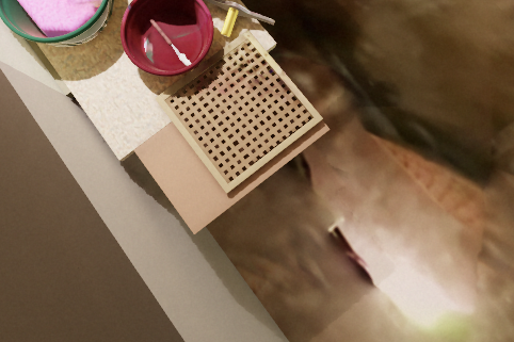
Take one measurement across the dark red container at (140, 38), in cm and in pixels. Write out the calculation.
Actual span ≈ 30.6 cm
Opposite edges: (120, 31), (214, 31)
Apparent span = 214 - 120 = 94 px
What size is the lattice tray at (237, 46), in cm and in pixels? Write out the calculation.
Actual span ≈ 39.8 cm
Opposite edges: (191, 145), (285, 73)
Apparent span = √((285 - 191)² + (145 - 73)²) = 118 px
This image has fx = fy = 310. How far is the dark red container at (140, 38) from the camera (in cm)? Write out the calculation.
Depth = focal length × actual span / apparent span = 310 × 30.6 / 94 = 100.9 cm
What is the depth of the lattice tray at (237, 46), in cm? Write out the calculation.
Depth = focal length × actual span / apparent span = 310 × 39.8 / 118 = 104.6 cm
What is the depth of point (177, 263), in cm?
94.4
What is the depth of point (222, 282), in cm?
127.3
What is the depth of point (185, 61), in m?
1.081
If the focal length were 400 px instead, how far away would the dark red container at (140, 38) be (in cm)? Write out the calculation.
Depth = focal length × actual span / apparent span = 400 × 30.6 / 94 = 130.2 cm
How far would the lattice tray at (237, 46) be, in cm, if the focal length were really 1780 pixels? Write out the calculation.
Depth = focal length × actual span / apparent span = 1780 × 39.8 / 118 = 600.4 cm
